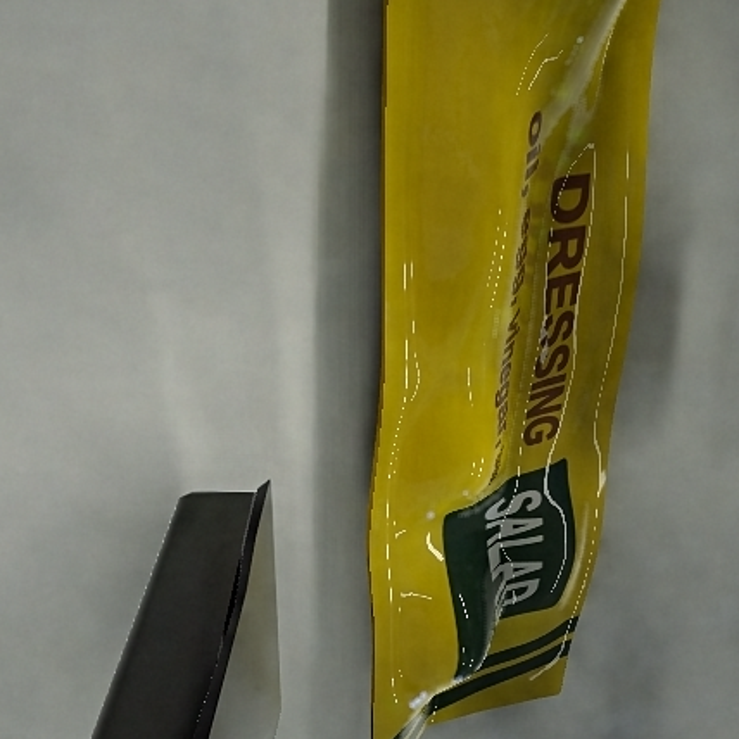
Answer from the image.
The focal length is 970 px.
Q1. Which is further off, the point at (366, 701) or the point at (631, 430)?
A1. point at (366, 701)

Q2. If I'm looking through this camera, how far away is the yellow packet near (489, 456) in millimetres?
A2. 87

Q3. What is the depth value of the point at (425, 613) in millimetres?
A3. 99

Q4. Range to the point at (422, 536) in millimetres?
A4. 96

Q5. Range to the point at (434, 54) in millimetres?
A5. 71

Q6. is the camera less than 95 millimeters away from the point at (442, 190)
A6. Yep.

